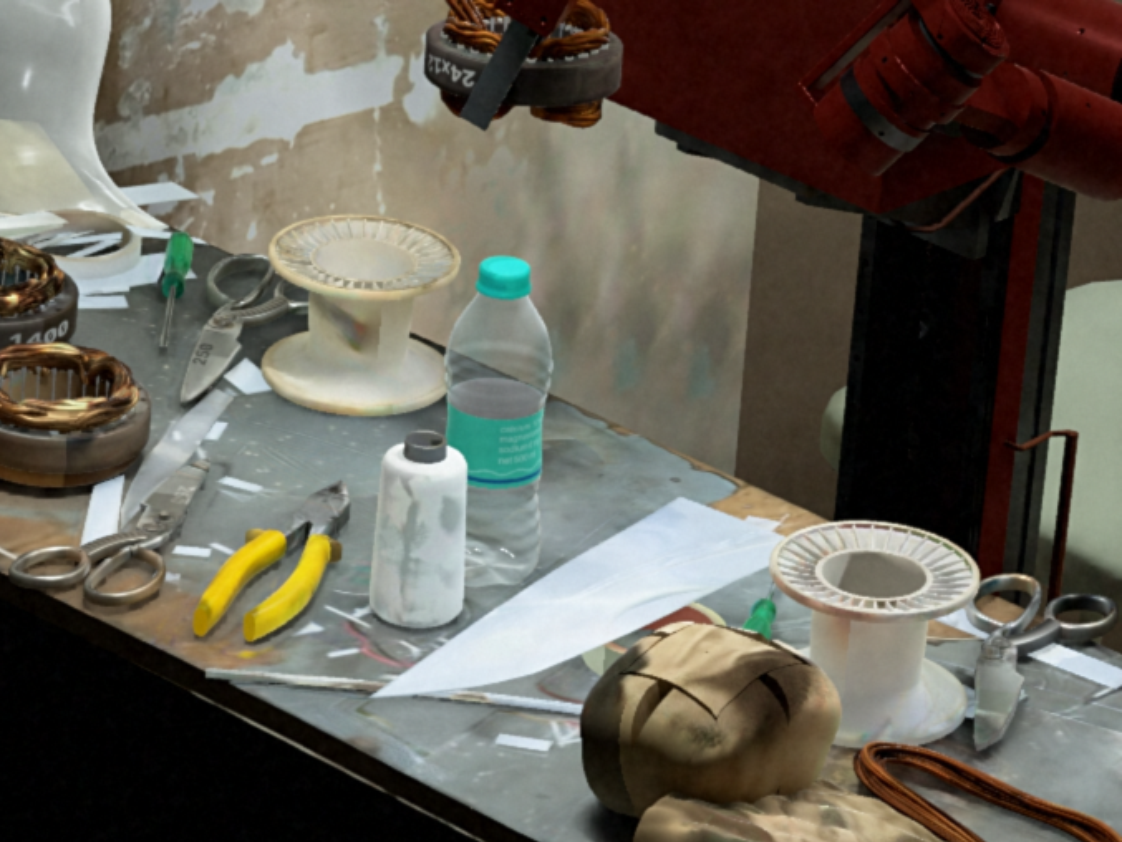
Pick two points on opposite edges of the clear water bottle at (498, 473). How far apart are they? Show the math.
Real size ≈ 19.8 cm
Opposite edges: (498, 300), (498, 583)
Apparent size = 583 - 300 = 283 px
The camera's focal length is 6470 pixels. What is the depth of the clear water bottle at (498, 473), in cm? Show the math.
Distance = focal length * real size / apparent size = 6470 * 19.8 / 283 = 452.7 cm
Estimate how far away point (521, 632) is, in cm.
422.5
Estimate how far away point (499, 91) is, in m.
4.332
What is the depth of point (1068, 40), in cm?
446.8
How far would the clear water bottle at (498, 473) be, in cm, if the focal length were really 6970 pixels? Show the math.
Distance = focal length * real size / apparent size = 6970 * 19.8 / 283 = 487.7 cm
